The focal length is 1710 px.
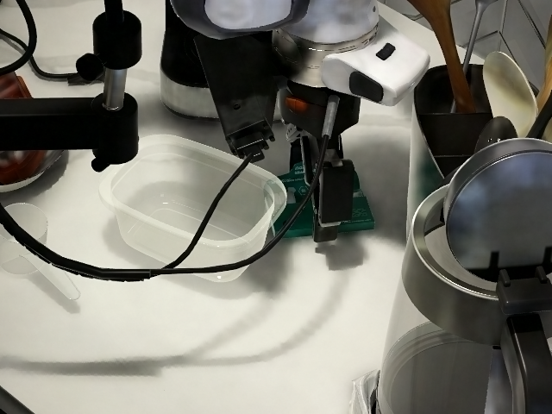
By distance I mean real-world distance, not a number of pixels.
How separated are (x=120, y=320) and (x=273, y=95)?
23.5cm

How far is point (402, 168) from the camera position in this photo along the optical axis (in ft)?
5.335

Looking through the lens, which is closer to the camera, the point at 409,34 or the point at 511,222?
the point at 511,222

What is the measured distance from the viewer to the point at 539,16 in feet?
5.490

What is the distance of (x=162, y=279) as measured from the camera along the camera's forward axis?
150.4cm

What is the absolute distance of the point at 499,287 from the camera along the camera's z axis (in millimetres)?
1166

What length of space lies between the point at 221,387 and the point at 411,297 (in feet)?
0.835

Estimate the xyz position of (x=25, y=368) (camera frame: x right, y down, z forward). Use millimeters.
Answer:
(-208, 134, 1422)

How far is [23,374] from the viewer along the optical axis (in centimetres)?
141.7

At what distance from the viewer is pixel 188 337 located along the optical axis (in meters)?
1.454

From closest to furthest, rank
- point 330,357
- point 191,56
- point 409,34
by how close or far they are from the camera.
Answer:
point 330,357
point 191,56
point 409,34

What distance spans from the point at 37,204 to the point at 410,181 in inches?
13.56

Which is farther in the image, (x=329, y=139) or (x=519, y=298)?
(x=329, y=139)

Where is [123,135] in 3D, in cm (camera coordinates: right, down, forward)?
(-8.0, -3.7, 90.1)

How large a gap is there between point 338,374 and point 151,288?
0.188 meters

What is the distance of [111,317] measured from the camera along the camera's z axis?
4.817 feet

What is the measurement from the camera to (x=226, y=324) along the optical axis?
4.813 ft

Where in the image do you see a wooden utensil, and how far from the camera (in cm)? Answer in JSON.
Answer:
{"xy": [442, 18], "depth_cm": 150.4}
